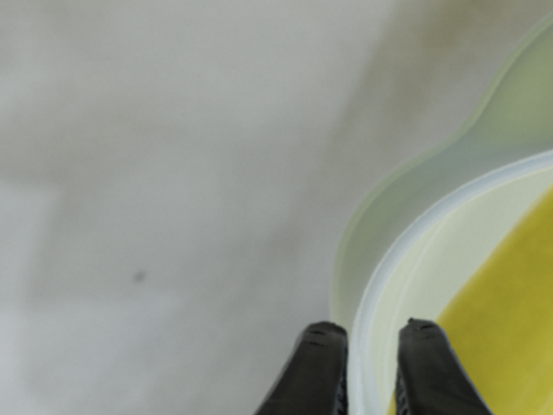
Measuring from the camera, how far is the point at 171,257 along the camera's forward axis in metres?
0.152

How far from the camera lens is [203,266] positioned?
0.157 m

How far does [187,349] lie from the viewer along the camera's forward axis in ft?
0.537

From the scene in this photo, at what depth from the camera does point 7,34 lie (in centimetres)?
12.2

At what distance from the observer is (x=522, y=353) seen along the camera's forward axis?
0.520ft

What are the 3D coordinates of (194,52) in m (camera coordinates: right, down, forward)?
(-0.012, -0.024, 0.137)

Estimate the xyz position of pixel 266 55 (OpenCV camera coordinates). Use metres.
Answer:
(-0.001, -0.025, 0.144)

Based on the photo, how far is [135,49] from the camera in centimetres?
13.2

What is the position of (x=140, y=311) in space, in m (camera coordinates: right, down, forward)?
(-0.024, 0.019, 0.154)

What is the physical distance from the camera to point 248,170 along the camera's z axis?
0.152m

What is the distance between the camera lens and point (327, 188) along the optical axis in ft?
0.536

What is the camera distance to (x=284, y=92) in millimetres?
149
